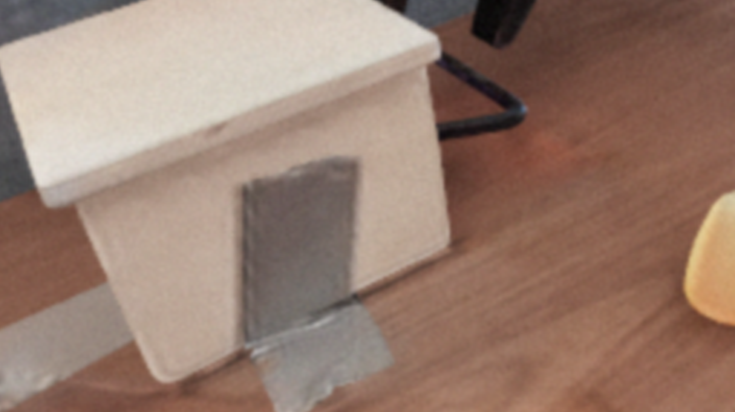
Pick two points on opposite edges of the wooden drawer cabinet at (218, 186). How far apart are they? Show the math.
Actual size ≈ 15.3 cm
Edge pixels: (35, 179), (443, 196)
Apparent size = √((443 - 35)² + (196 - 179)²) = 408 px
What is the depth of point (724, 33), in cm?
48.2
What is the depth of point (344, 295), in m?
0.331
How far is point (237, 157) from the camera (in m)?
0.283
